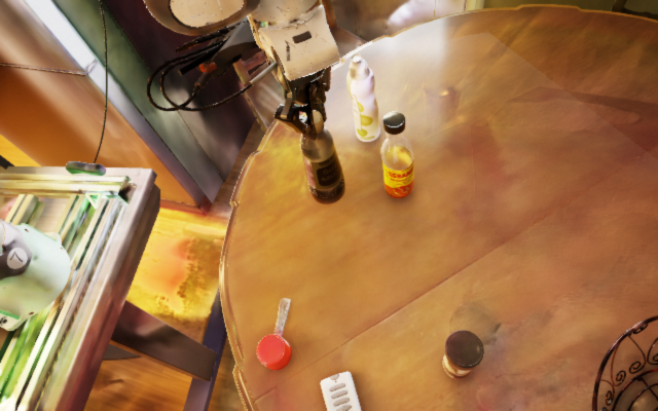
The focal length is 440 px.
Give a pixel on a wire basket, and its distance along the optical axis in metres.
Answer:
(627,333), 0.566 metres

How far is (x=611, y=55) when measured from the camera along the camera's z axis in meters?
0.945

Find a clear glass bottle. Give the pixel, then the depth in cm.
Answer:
[393, 160], 74.8 cm

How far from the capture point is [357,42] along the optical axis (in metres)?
1.529

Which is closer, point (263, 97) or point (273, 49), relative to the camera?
point (273, 49)

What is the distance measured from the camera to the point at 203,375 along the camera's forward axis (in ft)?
4.289

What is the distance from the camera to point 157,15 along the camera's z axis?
1.425ft

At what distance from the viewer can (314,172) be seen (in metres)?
0.746

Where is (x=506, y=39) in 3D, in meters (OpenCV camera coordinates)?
(0.409, -0.383, 1.019)

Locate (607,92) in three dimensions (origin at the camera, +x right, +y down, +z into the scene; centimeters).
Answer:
(56.6, -22.9, 89.9)

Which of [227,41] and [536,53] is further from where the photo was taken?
[536,53]

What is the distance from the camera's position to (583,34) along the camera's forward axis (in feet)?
3.243

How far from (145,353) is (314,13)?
0.882 meters

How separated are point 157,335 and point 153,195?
346 millimetres

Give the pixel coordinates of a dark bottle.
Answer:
(330,181)

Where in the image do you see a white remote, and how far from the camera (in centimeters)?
(340, 386), 68.0 centimeters

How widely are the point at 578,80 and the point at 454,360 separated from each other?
26.78 inches

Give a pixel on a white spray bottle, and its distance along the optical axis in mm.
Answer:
[358,71], 779 mm

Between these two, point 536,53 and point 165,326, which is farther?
point 165,326

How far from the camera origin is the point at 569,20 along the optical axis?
101.8cm

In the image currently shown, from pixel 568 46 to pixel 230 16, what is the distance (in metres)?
0.842

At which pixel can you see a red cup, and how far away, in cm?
[275, 349], 71.1 cm

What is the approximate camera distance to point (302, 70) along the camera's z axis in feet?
1.573
